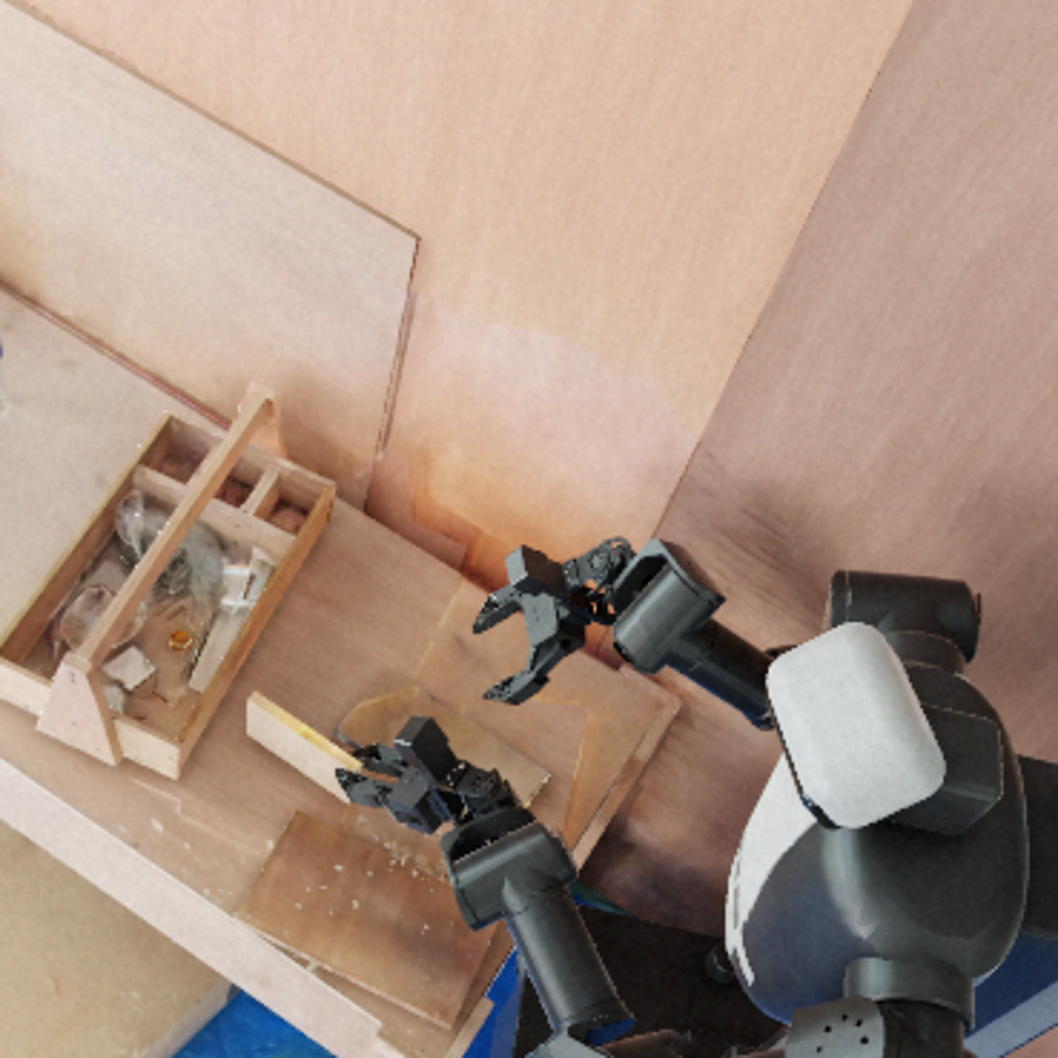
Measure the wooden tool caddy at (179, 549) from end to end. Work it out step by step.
Real size ≈ 54.3 cm
Edge pixels: (66, 743), (274, 390)
Size in the image = √((274 − 66)² + (743 − 390)²) = 410 px
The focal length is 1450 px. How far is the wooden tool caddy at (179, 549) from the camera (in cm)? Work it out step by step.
Depth = focal length × real size / size in the image = 1450 × 54.3 / 410 = 192.0 cm
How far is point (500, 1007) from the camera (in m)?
2.486
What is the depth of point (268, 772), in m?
1.888
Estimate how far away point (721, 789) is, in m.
2.190
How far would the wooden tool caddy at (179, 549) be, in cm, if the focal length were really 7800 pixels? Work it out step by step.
Depth = focal length × real size / size in the image = 7800 × 54.3 / 410 = 1033.0 cm
